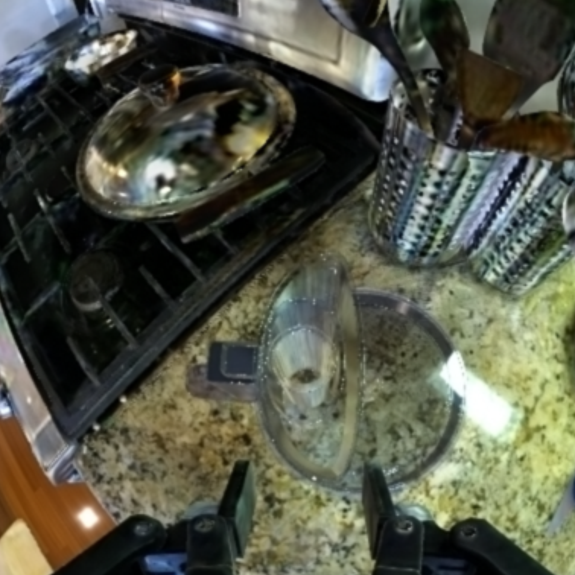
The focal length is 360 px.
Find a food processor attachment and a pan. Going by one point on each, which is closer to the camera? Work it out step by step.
Food processor attachment: pixel (320, 402), depth ≈ 20.0 cm
Pan: pixel (257, 178), depth ≈ 28.2 cm
Comparison: 20.0 < 28.2
Answer: food processor attachment
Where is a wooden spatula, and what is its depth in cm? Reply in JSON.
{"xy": [493, 95], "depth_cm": 22.6}
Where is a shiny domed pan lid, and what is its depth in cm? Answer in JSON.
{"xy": [151, 152], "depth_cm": 31.1}
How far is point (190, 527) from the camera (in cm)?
8.3
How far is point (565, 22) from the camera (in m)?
0.167
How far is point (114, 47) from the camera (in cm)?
58.7
